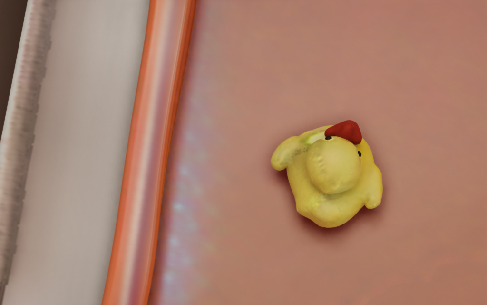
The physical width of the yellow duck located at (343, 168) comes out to 27 mm.
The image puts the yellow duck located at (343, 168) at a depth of 372 mm.
